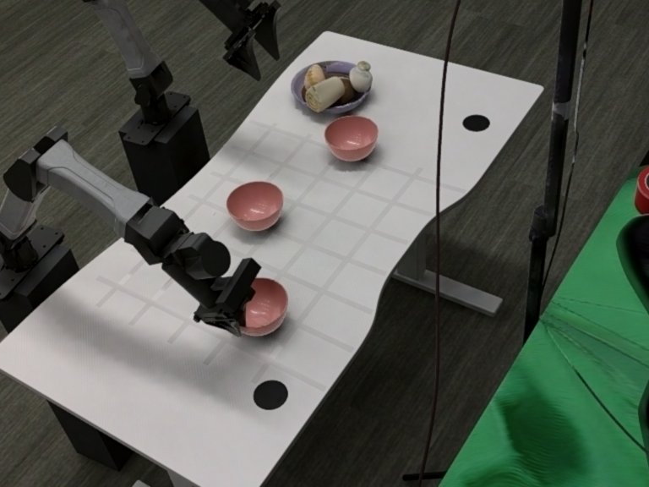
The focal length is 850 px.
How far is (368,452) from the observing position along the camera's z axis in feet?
7.009

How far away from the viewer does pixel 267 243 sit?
169.6 cm

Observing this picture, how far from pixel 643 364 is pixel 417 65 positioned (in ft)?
3.351

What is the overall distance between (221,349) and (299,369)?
15.1cm

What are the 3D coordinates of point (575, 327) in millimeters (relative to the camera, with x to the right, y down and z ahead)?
(399, 133, 1358)

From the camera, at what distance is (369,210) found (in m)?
1.734

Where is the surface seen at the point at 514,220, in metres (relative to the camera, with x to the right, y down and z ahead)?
(0.589, -0.072, 2.654)

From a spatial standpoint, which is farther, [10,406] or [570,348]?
[10,406]

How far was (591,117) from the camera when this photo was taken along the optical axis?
2964mm

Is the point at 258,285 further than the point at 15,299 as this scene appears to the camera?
No

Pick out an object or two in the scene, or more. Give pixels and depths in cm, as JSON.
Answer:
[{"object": "toy swiss roll", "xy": [330, 95], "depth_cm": 190.2}, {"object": "pink bowl", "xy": [243, 200], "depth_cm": 175.1}, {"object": "whitish toy food", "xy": [361, 73], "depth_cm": 194.0}]

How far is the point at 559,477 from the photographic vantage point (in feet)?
3.877

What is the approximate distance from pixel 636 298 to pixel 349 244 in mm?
545

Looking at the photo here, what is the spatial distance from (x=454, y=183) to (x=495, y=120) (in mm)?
228

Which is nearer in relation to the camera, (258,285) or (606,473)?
(606,473)

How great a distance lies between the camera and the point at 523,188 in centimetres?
274.7

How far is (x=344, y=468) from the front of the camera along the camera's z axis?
2.111 metres

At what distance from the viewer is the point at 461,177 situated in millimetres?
1779
